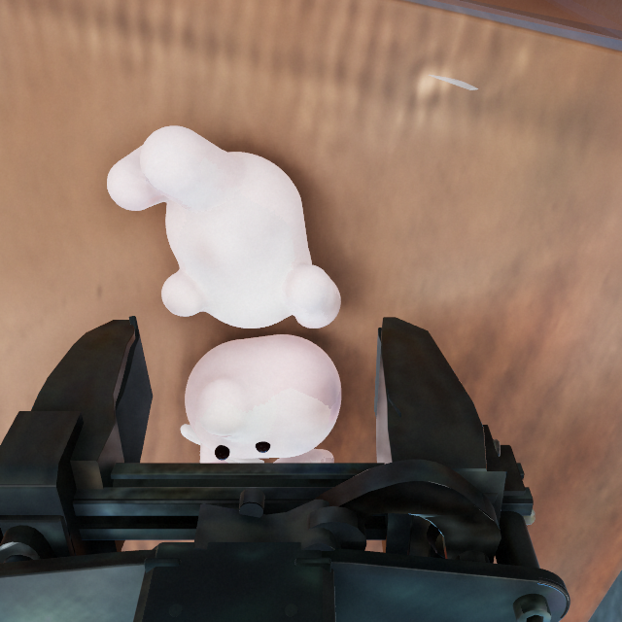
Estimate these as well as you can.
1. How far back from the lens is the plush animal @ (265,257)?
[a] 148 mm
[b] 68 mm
a
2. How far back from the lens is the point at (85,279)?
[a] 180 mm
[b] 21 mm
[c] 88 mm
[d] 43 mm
a
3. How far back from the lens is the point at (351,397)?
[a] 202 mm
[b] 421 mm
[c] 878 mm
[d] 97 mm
a
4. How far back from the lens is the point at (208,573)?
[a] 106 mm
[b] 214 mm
a
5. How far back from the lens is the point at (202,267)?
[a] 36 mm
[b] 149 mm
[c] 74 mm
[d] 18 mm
b
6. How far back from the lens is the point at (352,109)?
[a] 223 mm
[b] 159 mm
b
